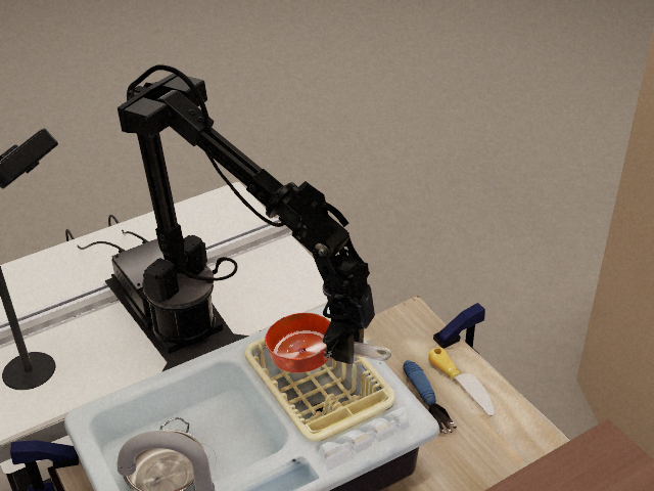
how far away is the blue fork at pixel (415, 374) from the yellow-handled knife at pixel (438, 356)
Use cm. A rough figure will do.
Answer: 5 cm
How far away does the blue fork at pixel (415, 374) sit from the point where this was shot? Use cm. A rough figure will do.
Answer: 125 cm
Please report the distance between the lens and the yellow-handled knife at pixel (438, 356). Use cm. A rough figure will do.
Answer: 128 cm
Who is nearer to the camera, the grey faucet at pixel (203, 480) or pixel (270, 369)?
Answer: The grey faucet at pixel (203, 480)
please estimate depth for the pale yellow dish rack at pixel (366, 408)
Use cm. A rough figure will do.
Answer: 111 cm
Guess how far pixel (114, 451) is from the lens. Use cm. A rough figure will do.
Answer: 115 cm
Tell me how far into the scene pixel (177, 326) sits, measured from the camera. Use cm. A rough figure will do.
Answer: 125 cm
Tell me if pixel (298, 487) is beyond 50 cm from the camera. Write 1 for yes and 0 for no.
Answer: 1
